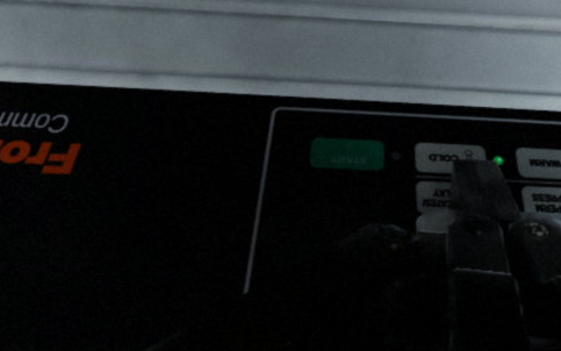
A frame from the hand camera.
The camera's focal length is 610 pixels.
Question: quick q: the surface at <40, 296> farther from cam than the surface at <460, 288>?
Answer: Yes.

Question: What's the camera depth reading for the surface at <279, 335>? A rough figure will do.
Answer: 0.10 m.

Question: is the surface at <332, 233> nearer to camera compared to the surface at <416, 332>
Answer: No.

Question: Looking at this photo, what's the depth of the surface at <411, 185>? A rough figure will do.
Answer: 0.19 m.

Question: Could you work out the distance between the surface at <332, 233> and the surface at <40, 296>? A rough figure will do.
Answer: 0.08 m.

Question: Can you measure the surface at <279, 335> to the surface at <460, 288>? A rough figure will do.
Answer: 0.03 m.

